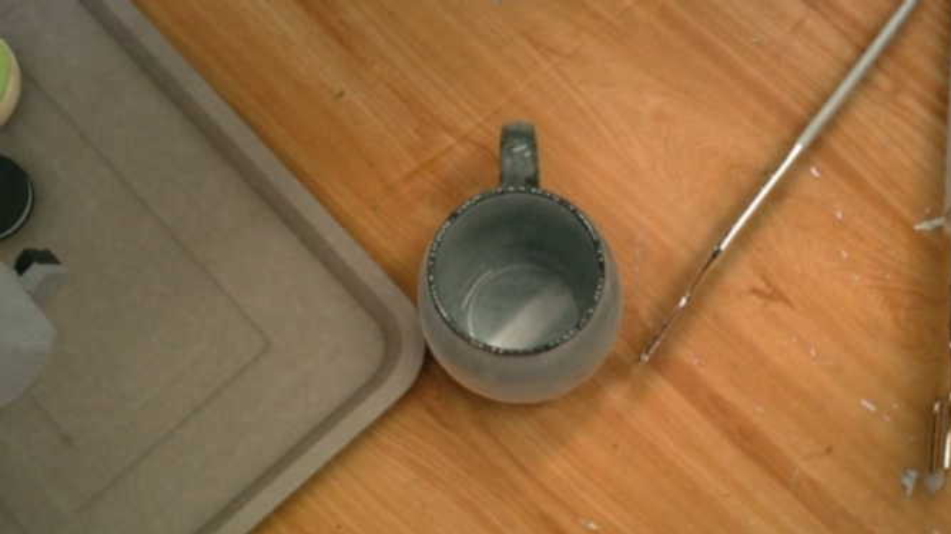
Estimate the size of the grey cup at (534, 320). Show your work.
Physical size ≈ 10.1 cm
Opposite edges: (462, 203), (575, 387)
Size in pixels = √((575 − 462)² + (387 − 203)²) = 216 px
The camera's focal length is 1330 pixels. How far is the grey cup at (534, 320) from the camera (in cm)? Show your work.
Distance = focal length × physical size ÷ size in pixels = 1330 × 10.1 ÷ 216 = 62.2 cm
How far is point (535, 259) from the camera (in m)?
0.679
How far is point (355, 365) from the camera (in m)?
0.675
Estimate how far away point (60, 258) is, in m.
0.689
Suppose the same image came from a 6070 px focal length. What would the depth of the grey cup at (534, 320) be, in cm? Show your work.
Distance = focal length × physical size ÷ size in pixels = 6070 × 10.1 ÷ 216 = 283.8 cm
